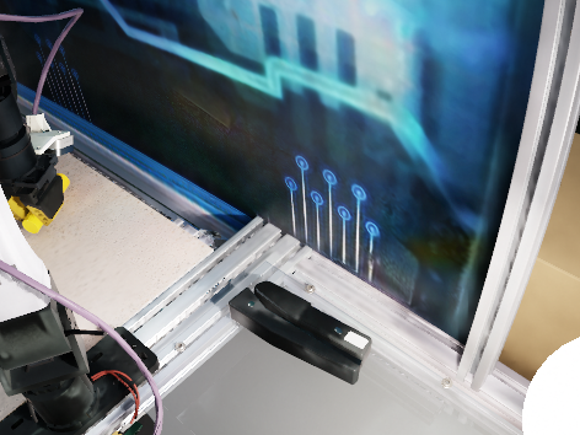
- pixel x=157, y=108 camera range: 31.3 inches.
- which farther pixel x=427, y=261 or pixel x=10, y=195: Pixel x=10, y=195.
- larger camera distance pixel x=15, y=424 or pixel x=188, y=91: Pixel x=188, y=91.
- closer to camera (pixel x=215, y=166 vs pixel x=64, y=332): Pixel x=64, y=332.
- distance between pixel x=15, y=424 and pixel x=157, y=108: 17.0 inches.
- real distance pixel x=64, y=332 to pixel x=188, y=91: 13.1 inches.
